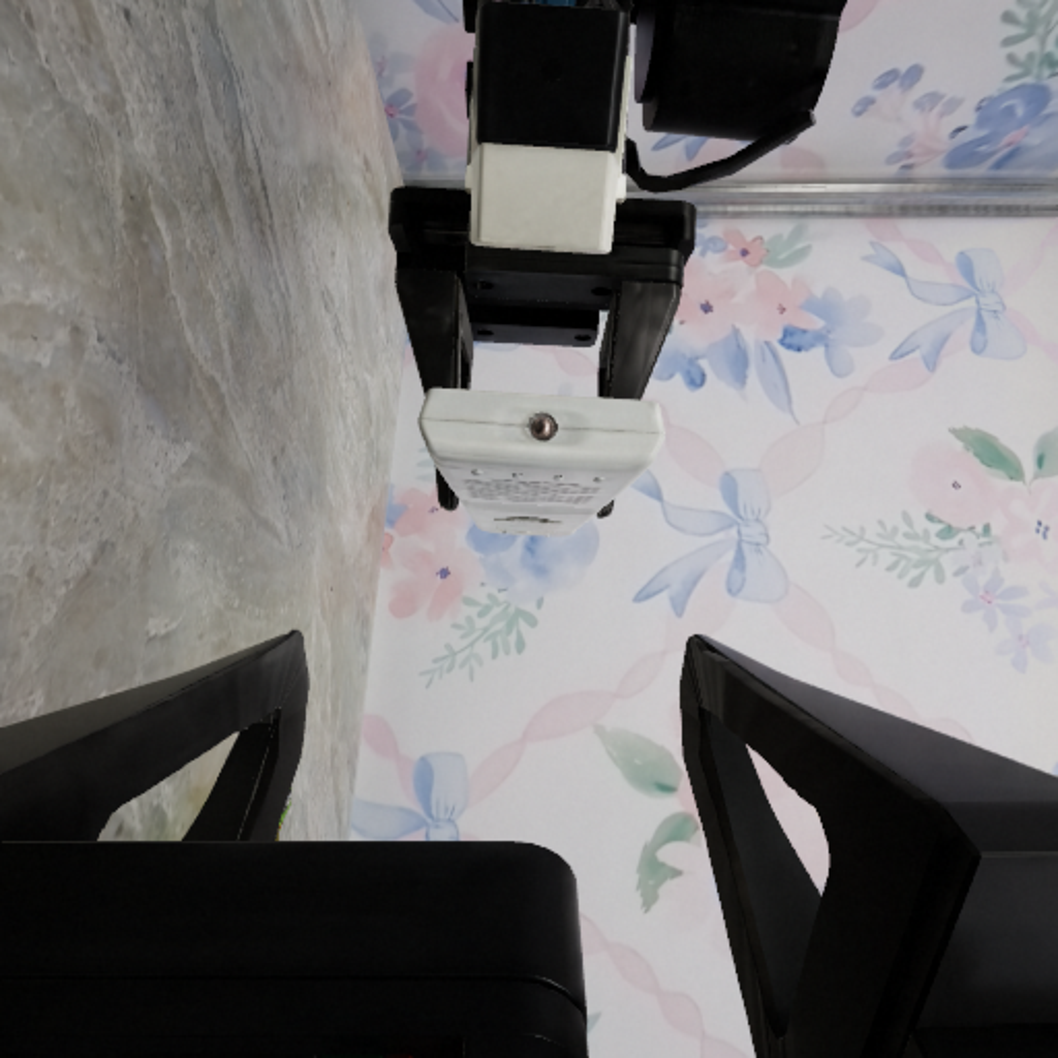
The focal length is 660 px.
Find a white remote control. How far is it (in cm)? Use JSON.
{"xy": [480, 439], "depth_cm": 12.8}
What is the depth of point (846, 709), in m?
0.081
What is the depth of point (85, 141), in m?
0.232
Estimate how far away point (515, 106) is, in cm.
13.7
